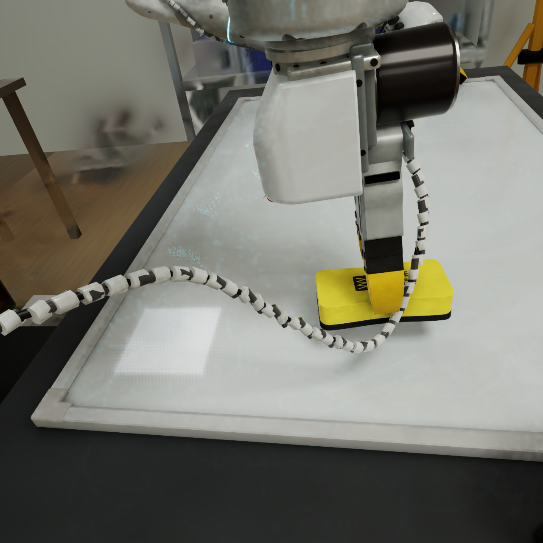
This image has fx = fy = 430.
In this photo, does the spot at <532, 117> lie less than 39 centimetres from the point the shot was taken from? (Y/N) N
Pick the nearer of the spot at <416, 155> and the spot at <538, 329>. the spot at <538, 329>
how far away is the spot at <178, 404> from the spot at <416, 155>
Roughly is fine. around 55 centimetres
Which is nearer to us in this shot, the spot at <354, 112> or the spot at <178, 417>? the spot at <354, 112>
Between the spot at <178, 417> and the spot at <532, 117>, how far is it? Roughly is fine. around 77 centimetres
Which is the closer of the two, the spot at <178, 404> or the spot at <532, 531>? the spot at <532, 531>
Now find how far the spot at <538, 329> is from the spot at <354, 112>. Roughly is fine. around 28 centimetres
